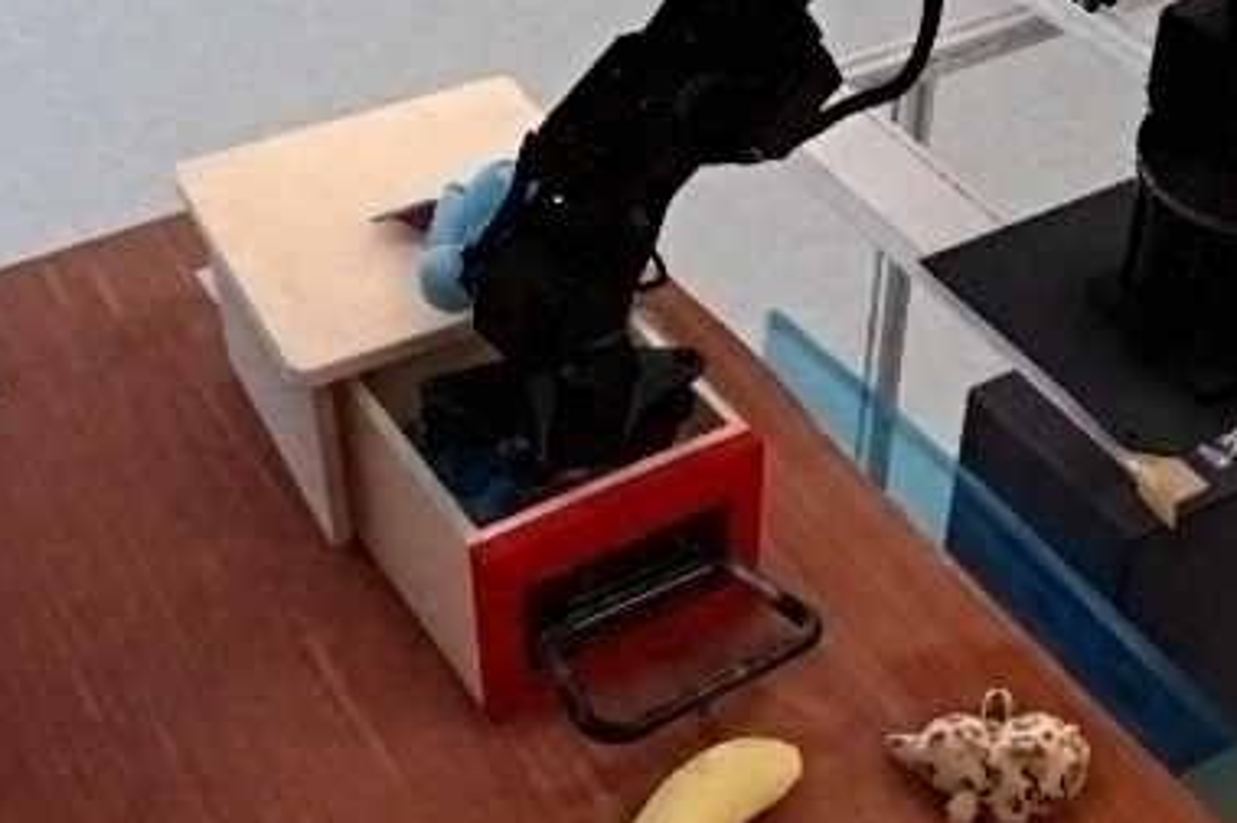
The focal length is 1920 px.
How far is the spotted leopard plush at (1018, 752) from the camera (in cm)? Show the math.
Actual span ≈ 5.2 cm
Edges: (940, 788), (1076, 727)
Span in pixels = √((1076 − 940)² + (788 − 727)²) = 149 px
Depth = focal length × actual span / span in pixels = 1920 × 5.2 / 149 = 67.0 cm
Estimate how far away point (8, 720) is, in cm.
70.5
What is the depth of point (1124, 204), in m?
0.927
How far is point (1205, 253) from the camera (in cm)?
78.3
